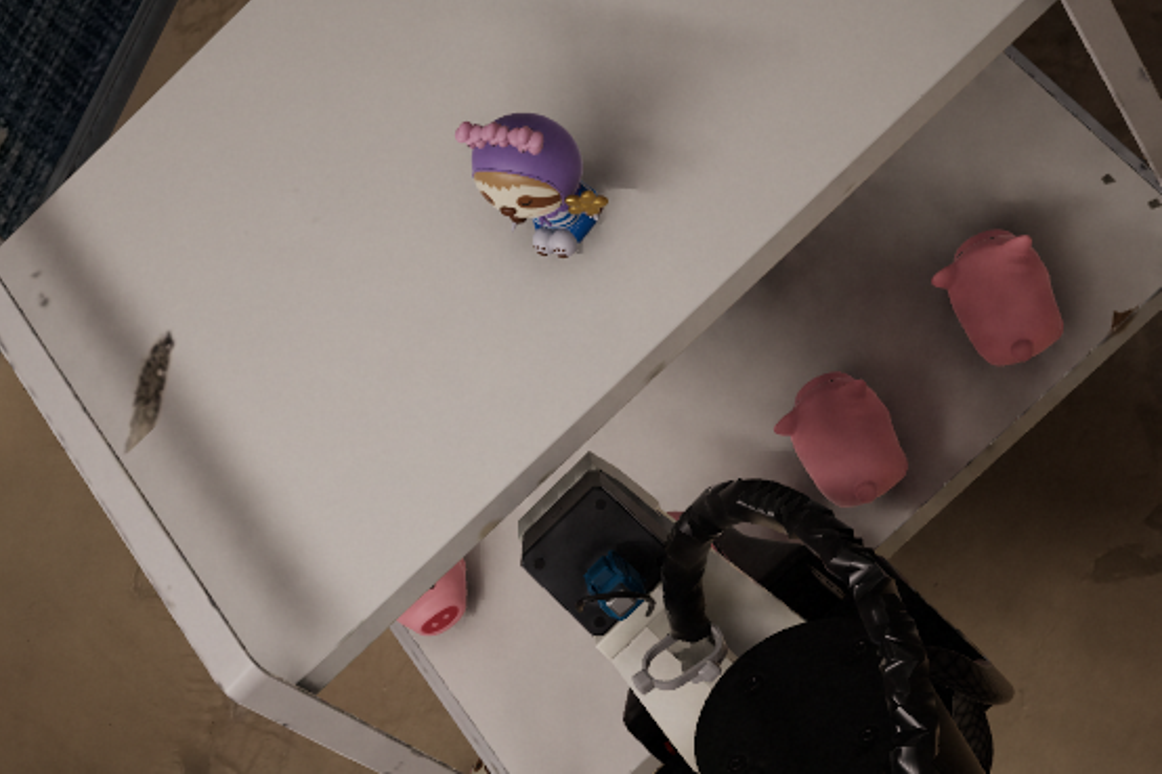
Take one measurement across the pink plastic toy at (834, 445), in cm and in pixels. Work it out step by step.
True size ≈ 3.3 cm
Opposite edges: (805, 468), (887, 406)
Size in pixels = sqrt((887 - 805)^2 + (468 - 406)^2) = 103 px
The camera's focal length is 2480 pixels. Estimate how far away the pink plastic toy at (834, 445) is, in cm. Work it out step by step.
Depth = focal length * true size / size in pixels = 2480 * 3.3 / 103 = 79.5 cm
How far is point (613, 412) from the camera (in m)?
0.661
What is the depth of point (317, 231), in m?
0.720
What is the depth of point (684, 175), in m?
0.668
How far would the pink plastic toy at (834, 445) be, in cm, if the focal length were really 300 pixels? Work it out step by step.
Depth = focal length * true size / size in pixels = 300 * 3.3 / 103 = 9.6 cm
